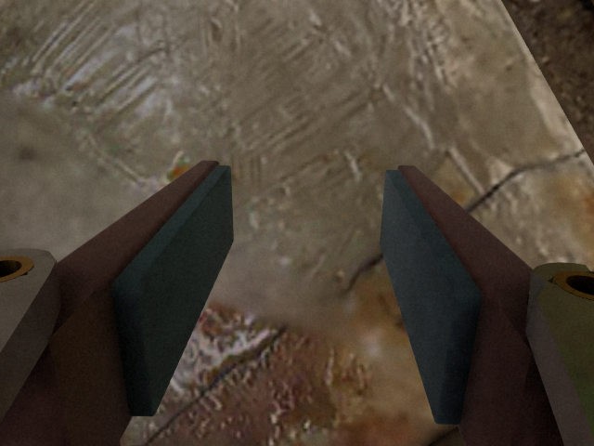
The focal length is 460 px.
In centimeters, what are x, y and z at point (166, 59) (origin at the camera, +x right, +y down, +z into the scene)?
(-7.0, -8.7, 24.6)

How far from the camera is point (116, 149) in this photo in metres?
0.247

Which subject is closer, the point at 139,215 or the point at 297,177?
the point at 139,215

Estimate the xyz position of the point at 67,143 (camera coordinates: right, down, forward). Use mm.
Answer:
(-123, -43, 249)

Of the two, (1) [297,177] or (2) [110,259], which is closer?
(2) [110,259]

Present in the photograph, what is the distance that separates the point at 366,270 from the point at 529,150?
107mm

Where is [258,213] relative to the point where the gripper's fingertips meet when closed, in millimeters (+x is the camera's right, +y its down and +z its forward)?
(-23, -1, 133)

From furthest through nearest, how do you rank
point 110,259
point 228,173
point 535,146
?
1. point 535,146
2. point 228,173
3. point 110,259

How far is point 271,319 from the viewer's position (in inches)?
9.57

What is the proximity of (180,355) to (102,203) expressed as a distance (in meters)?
0.199

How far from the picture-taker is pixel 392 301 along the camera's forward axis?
0.786 ft

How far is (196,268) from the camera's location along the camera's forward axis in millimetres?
79

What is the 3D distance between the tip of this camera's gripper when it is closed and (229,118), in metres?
0.148

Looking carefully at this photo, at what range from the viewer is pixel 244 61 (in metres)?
0.244

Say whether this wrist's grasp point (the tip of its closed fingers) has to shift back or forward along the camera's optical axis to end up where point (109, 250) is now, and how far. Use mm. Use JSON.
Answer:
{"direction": "back", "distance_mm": 51}

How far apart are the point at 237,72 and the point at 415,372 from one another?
0.606 ft

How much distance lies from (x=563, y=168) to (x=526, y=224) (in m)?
0.035

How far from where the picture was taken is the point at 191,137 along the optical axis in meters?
0.245

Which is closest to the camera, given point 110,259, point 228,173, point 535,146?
point 110,259

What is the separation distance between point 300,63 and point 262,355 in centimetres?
15.6

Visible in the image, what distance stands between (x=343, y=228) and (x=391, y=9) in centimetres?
11.8

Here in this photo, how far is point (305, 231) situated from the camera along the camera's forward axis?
0.242 meters

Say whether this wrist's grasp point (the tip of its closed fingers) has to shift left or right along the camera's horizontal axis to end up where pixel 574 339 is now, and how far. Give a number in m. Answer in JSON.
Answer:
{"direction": "right", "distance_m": 0.018}

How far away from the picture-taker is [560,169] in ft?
0.771

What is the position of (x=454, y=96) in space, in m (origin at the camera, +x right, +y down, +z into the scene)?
(0.083, -0.067, 0.238)

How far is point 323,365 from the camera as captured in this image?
0.793 ft
